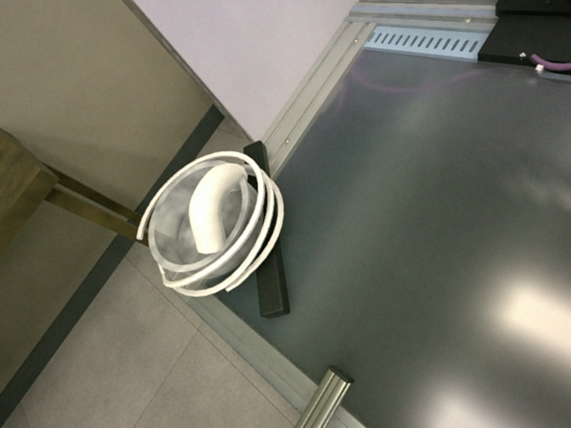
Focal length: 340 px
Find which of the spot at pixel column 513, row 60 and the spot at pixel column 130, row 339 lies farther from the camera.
The spot at pixel column 130, row 339.

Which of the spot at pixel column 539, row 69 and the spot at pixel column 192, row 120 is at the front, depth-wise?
The spot at pixel column 539, row 69.

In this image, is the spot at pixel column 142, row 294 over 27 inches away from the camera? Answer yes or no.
Yes.

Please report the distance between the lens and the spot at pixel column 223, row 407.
Around 45.7 inches.

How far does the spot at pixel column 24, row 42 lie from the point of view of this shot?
Around 44.9 inches.

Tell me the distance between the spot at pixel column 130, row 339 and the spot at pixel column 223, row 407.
Around 21.9 inches.

